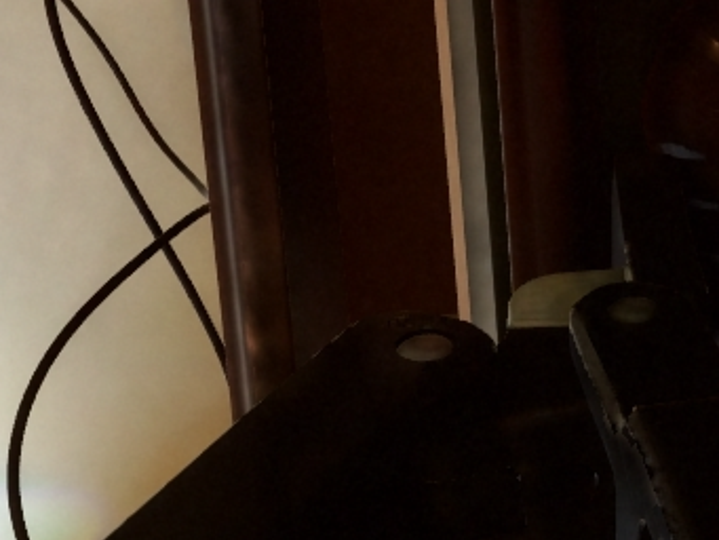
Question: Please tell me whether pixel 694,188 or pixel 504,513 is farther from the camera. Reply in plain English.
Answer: Probably pixel 694,188.

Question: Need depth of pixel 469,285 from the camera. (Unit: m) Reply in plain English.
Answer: About 0.190 m.

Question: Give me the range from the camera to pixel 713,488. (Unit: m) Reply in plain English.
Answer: About 0.093 m from the camera.

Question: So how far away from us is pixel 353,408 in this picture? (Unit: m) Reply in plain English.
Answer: That's 0.113 m.

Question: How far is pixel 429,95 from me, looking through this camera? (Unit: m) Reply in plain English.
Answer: 0.488 m or so.

